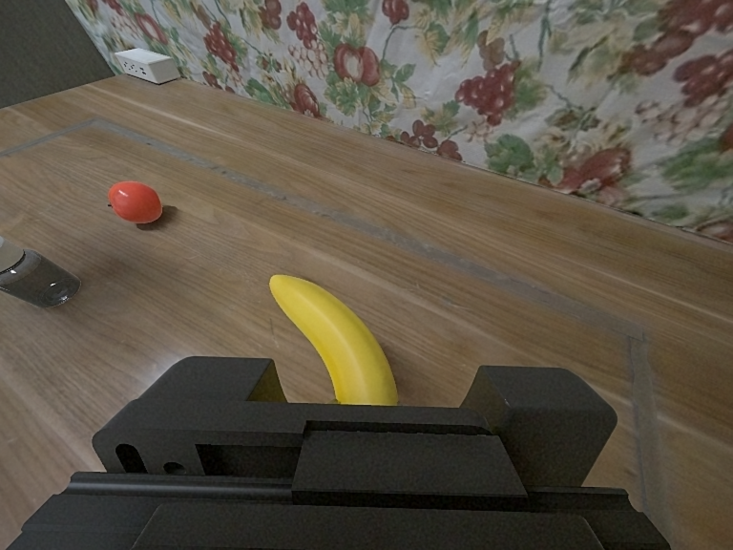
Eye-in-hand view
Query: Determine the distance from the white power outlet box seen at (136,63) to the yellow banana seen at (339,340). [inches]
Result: approximately 37.7 in
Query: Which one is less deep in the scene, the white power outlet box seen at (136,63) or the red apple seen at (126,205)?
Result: the red apple
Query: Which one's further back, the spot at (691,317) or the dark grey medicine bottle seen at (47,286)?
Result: the spot at (691,317)
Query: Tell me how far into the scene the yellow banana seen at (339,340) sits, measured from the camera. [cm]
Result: approximately 15.2 cm
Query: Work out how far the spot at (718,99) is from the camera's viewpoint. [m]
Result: approximately 0.311 m
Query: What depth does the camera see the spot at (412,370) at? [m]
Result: approximately 0.261 m
